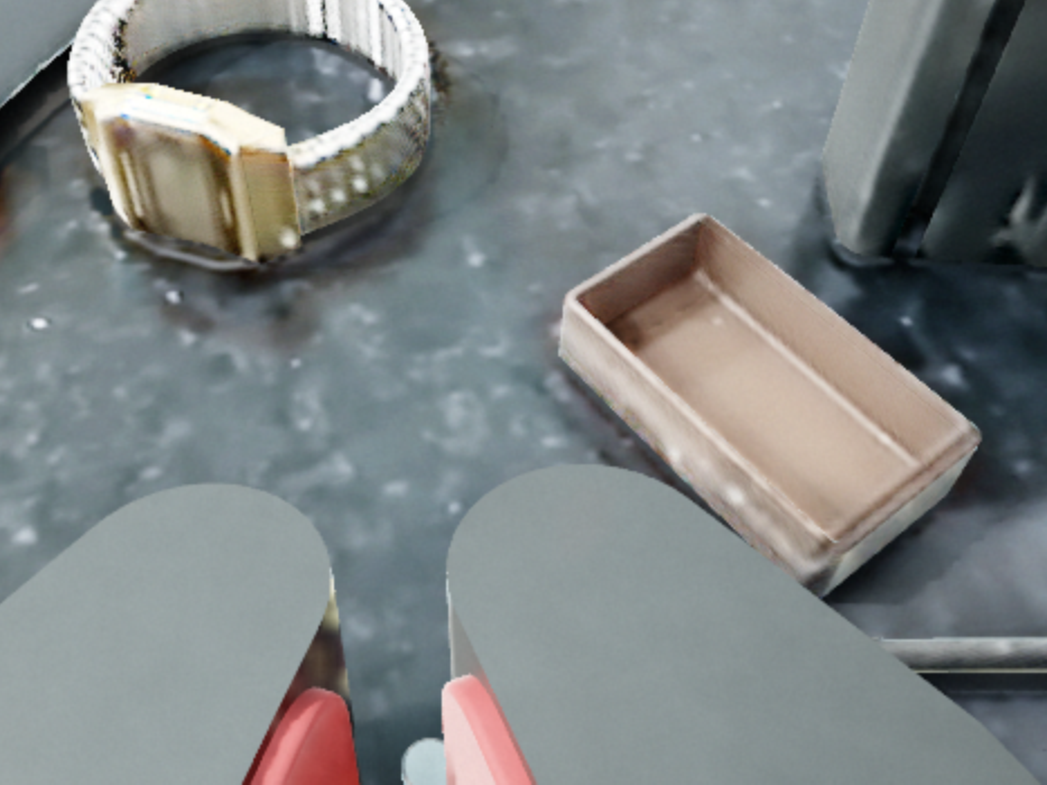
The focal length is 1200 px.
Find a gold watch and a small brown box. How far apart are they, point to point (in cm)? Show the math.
Gold watch: at (281, 198), depth ≈ 18.2 cm
Small brown box: at (882, 454), depth ≈ 16.3 cm
Difference across the image ≈ 9.2 cm
Depth difference = 18.2 - 16.3 = 1.9 cm
Total distance = √(difference across the image² + depth difference²) = √(9.2² + 1.9²) = 9.4 cm
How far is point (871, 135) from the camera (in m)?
0.172
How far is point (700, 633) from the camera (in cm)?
10.0
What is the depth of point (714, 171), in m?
0.200
